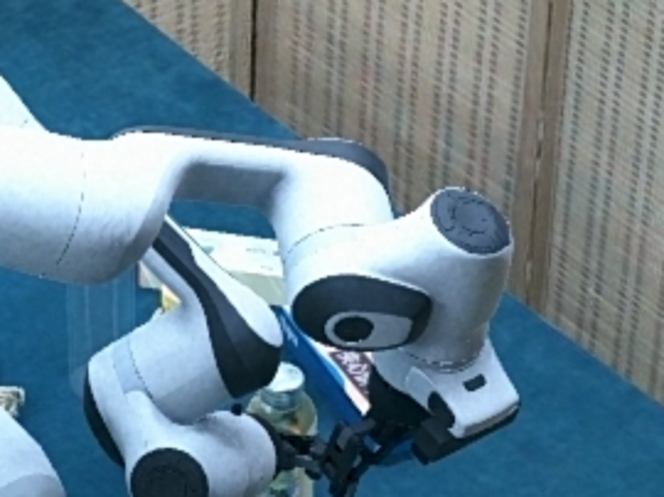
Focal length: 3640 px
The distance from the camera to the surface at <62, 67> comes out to 4.08 m.
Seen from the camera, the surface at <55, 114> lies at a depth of 4.02 m.
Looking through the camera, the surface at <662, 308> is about 4.16 m away.
